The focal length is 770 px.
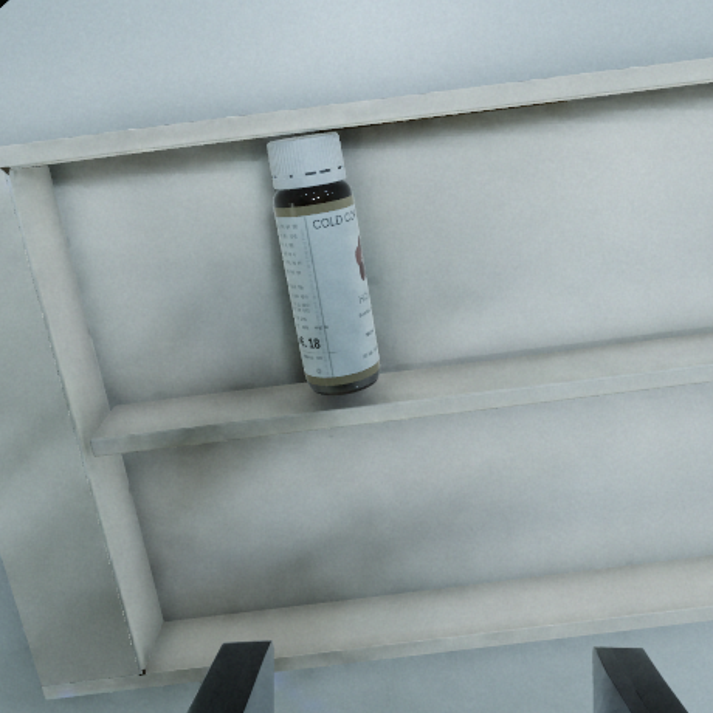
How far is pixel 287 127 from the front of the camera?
0.212 metres

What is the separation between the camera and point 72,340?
24.7cm

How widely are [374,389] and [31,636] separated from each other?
14.2 centimetres

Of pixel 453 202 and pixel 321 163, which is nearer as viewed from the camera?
pixel 321 163

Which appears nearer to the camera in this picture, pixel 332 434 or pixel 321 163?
pixel 321 163

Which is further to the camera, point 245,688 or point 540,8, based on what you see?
point 540,8

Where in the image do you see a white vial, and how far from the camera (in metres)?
(323, 320), 0.230 metres

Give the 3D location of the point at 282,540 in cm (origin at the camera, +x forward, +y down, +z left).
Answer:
(28.4, 6.6, 2.6)

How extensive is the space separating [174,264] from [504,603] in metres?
0.164

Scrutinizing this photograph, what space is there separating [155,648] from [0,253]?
0.149m

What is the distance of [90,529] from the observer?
25.5 centimetres

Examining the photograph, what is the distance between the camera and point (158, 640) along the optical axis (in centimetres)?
28.8

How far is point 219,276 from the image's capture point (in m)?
0.253

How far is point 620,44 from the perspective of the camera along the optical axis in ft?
0.742

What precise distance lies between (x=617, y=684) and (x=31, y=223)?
0.200 meters

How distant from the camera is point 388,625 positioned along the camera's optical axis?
276 mm

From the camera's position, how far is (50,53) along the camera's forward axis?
0.768 feet

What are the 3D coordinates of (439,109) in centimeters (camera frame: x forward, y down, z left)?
(20.9, -6.8, -2.3)
